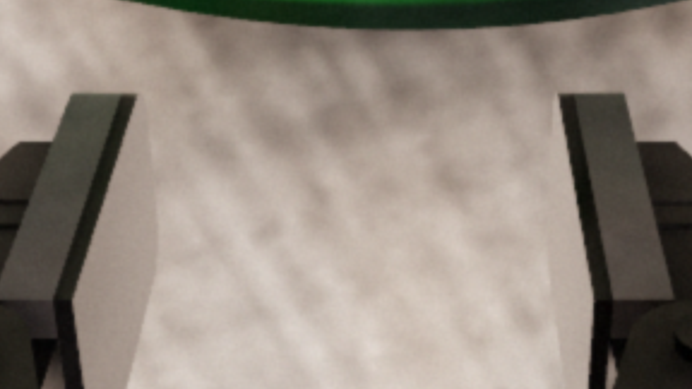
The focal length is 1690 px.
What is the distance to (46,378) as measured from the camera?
0.139 metres

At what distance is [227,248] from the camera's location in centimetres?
20.5

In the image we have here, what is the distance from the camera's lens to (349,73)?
0.192m

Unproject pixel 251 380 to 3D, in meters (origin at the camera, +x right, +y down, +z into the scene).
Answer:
(-0.012, 0.023, 0.215)

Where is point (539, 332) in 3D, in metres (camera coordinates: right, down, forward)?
(0.024, 0.017, 0.209)

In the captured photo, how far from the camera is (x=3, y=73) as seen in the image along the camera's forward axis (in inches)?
7.63

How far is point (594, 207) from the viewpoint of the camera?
149 mm

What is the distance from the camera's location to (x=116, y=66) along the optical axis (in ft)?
0.633

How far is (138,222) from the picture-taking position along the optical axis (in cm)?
16.9

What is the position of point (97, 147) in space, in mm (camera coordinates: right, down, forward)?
(-23, -4, 160)

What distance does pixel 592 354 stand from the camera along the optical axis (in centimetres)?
14.1

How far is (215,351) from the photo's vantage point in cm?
21.2
